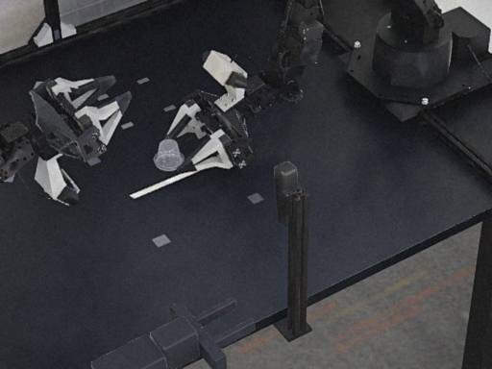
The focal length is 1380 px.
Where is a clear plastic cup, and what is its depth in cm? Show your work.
Pixel: (169, 148)
Edges: (168, 139), (168, 168)
Apparent span = 168 − 139 = 29 px
Real span ≈ 4.4 cm
Distance = focal length × real span ÷ apparent span = 1380 × 4.4 ÷ 29 = 209.4 cm
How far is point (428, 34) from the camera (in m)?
2.231
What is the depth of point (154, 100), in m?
2.319
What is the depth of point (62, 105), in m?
1.974
